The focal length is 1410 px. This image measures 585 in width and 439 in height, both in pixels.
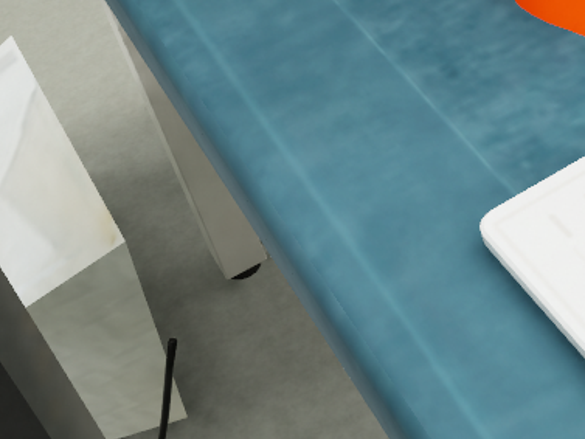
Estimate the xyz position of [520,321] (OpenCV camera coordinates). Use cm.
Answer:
(4.5, 2.0, 28.0)

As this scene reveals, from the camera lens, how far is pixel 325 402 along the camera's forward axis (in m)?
1.160

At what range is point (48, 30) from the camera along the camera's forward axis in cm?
156.8

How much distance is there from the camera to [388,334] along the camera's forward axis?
0.938 feet

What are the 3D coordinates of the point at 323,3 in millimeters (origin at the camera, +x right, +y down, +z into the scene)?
(8, -55, 358)

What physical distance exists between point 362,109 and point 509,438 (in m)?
0.097

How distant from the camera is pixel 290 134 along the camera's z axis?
1.082ft

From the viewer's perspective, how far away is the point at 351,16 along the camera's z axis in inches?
13.87

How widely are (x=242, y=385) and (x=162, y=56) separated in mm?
846

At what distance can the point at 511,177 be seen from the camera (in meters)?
0.305

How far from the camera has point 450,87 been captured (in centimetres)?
32.7

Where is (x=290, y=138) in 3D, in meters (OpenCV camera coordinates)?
(0.000, -0.019, 0.329)

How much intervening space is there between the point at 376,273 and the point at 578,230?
1.70 inches

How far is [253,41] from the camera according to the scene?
35.5 cm

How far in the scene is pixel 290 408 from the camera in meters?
1.164
